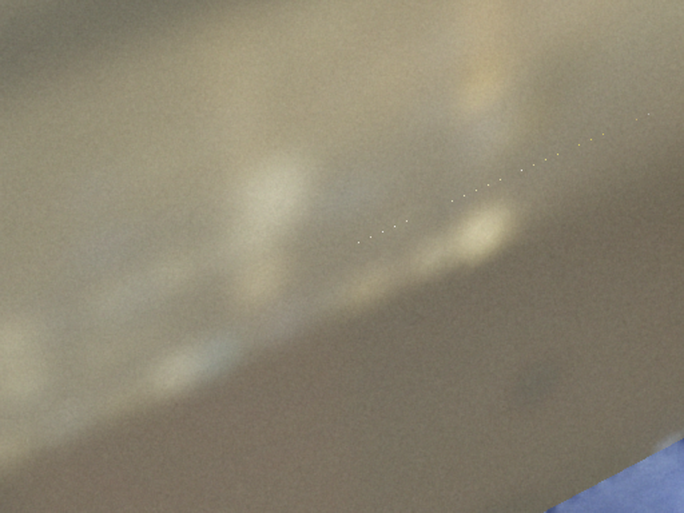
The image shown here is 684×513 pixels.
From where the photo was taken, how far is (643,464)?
11.189 feet

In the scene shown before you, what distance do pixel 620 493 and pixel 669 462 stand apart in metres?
0.134

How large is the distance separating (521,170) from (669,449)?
1044mm

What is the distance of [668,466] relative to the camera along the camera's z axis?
3.401 meters

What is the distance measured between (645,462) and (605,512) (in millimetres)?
157

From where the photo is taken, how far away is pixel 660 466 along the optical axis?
3.403m

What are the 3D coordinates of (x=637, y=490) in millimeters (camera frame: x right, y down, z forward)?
(609, 482, 3362)

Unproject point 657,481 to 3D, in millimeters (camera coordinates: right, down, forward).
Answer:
(653, 465, 3376)

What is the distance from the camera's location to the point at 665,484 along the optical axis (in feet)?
11.056

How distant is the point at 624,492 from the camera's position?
11.030ft

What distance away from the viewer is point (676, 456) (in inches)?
134.65

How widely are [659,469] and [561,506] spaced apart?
22.7 cm

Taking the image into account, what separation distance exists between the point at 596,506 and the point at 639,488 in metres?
0.102

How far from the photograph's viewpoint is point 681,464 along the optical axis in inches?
134.03

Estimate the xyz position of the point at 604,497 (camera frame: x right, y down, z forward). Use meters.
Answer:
(0.539, 0.495, 3.355)

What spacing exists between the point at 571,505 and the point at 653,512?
0.167 metres

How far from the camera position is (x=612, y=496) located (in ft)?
11.012

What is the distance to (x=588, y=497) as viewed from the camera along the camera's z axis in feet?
11.016
